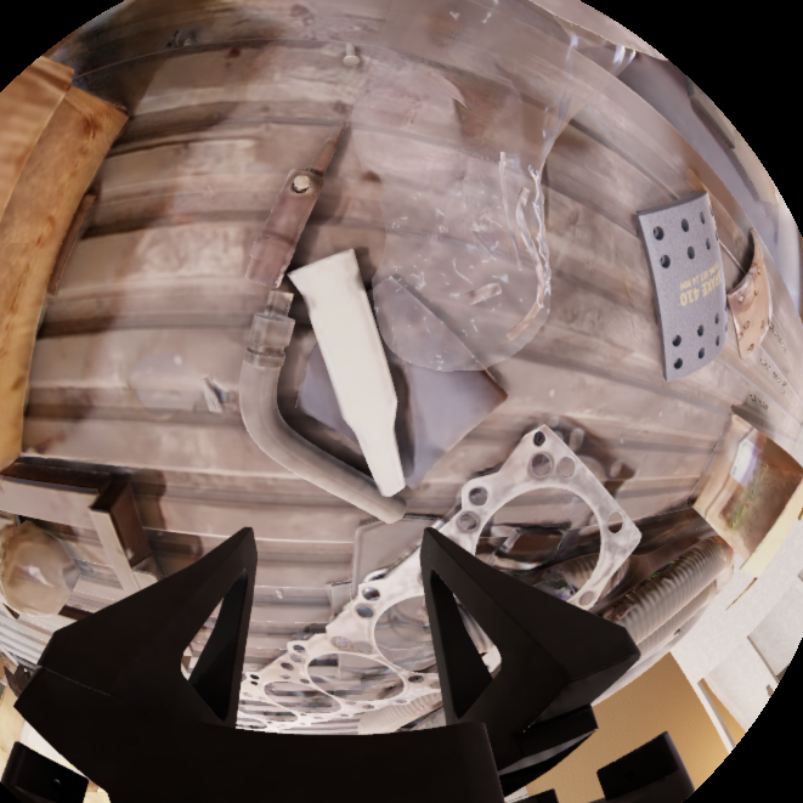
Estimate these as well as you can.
| offset from gripper axis to the white tapered bar at (350, 331) | right by 0.4 inches, up by 2.0 inches |
| offset from gripper axis to the clear plastic bag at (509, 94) | right by 3.0 inches, up by 7.2 inches |
| offset from gripper axis to the grey perforated brake lining plate at (700, 272) | right by 15.1 inches, up by 6.3 inches |
| the silver cylinder head gasket at (580, 482) L/R of the gripper | right |
| lateral move to align with the spot at (575, 414) | right by 9.8 inches |
